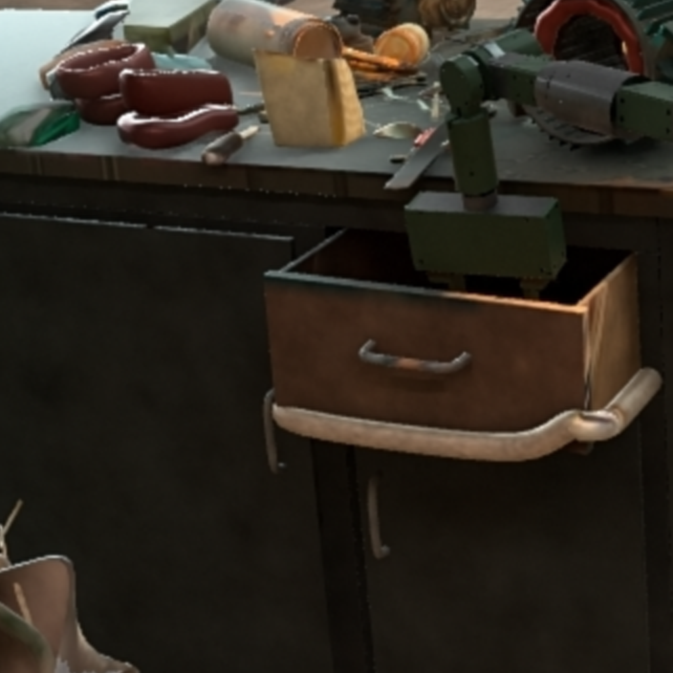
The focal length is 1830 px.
The z-distance from the camera to the pale yellow block at pixel 311,114 is 2.10 m.
Measured from the camera, the dark red coil at pixel 87,78 is 2.27 m away.
The spot at pixel 24,112 appears at a camera distance of 2.22 m.
Seen from the camera, the spot at pixel 244,200 lies at a depth of 2.12 m.
In this image, the depth of the spot at pixel 82,510 is roughly 2.40 m.
